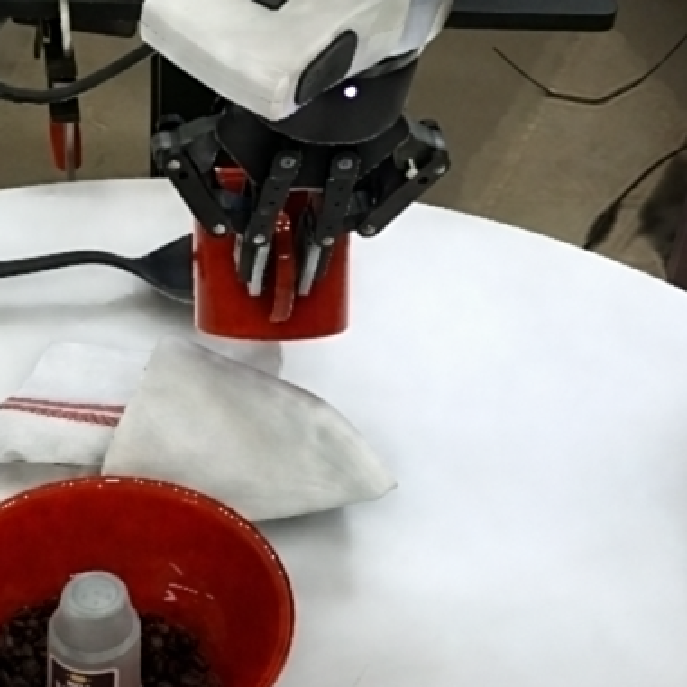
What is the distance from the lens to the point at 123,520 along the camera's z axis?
0.701m

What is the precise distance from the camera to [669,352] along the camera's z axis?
2.973 ft

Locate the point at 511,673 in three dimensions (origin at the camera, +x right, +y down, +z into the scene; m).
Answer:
(0.079, 0.155, 0.699)

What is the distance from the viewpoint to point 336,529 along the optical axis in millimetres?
762

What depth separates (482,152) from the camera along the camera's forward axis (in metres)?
2.519

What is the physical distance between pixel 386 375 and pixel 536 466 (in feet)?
0.349

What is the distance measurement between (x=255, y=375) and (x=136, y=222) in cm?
24.9

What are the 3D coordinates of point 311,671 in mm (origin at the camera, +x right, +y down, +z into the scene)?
(-15, 152, 689)

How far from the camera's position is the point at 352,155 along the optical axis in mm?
618

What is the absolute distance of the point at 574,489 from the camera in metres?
0.802

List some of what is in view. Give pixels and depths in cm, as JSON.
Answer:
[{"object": "red bowl", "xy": [219, 549], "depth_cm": 69.0}]

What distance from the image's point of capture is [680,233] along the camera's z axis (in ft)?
7.226

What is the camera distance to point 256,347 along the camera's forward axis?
31.93 inches

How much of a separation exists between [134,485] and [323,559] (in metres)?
0.110
